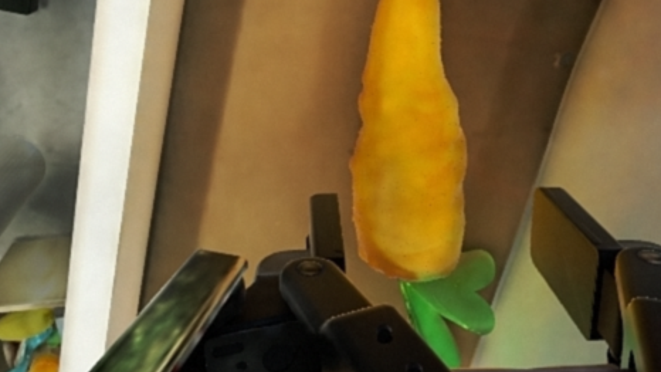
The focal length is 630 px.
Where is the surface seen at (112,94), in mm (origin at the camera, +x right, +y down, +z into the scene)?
(-50, -21, 140)

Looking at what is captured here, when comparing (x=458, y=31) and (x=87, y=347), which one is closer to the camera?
(x=87, y=347)

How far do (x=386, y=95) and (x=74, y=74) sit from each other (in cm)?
57.5

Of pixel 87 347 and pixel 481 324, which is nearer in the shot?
pixel 87 347

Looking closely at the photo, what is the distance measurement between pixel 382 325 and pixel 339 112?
141 mm

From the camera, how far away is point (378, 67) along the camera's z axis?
0.201 m

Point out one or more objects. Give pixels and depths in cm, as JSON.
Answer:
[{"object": "carrot plushie", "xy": [402, 90], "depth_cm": 19.9}]

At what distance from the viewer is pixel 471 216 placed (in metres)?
0.261

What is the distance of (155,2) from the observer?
5.44 inches

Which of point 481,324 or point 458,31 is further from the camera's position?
point 481,324

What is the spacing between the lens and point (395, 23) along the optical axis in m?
0.193

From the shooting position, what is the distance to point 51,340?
70.6 centimetres

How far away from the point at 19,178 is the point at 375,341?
2.140 feet

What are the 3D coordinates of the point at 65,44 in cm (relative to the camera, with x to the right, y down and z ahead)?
(-28.9, -15.5, 66.4)

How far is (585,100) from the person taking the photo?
23.1 centimetres

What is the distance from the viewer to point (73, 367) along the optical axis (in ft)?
0.574

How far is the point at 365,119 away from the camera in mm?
209

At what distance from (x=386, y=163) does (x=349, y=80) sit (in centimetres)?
4.0
